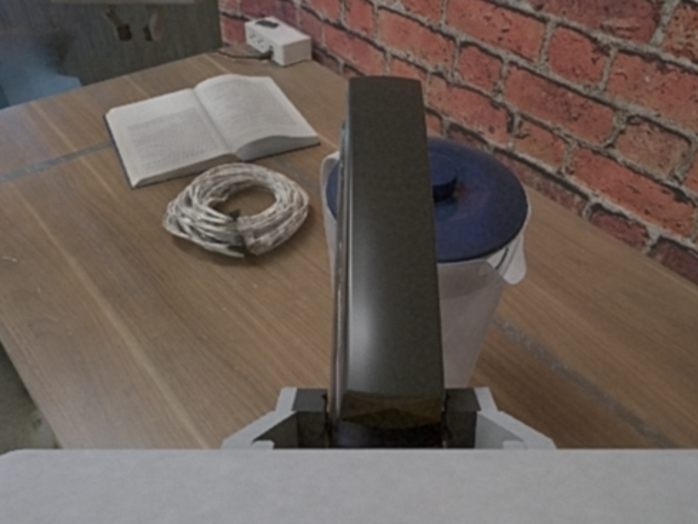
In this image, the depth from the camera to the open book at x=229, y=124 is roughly ninety-eight centimetres.
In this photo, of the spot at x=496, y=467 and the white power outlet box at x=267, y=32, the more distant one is the white power outlet box at x=267, y=32.
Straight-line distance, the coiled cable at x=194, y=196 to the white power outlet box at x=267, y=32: fifty-six centimetres.
